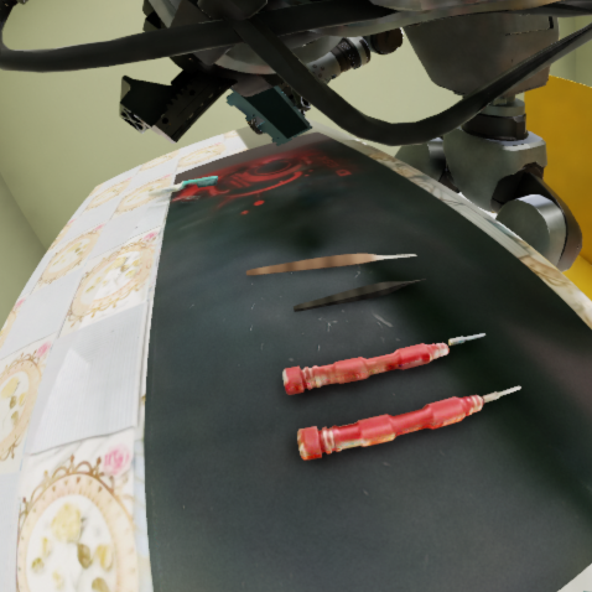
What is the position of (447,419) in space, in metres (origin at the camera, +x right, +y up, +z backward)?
(0.074, -0.058, -0.137)

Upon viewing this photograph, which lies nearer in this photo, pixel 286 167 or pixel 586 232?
pixel 286 167

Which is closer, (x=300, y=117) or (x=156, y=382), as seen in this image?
(x=156, y=382)

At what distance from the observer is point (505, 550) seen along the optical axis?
0.09 meters

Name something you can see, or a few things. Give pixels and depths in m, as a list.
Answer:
- red screwdriver (320,440): 0.141 m
- brown tweezers (357,258): 0.250 m

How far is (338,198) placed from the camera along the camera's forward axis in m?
0.34

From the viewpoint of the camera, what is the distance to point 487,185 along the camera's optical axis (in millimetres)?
347

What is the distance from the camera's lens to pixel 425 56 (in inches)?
12.09

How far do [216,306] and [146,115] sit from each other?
165mm

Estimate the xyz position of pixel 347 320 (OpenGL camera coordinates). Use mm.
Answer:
(33, -15, -209)

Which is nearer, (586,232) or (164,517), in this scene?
(164,517)

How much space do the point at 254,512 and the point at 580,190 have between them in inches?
35.31

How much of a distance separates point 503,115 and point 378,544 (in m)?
0.43

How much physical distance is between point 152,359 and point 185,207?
273mm

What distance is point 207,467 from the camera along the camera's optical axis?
149 millimetres

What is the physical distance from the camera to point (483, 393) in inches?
5.90

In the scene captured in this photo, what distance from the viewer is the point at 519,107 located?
28.3cm

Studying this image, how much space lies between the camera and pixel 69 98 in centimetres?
137.8
